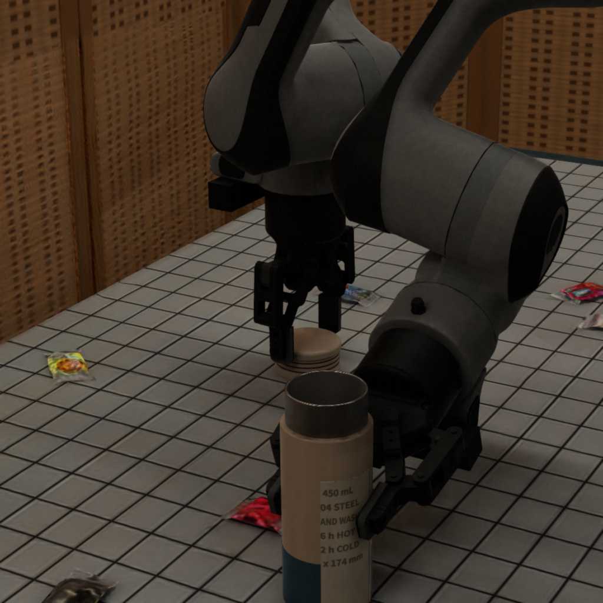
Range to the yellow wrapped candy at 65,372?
I'd say 1.42 metres.
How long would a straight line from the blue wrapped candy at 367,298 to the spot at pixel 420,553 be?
Estimated: 0.51 metres.
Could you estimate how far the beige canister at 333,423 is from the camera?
Estimated at 0.99 metres.
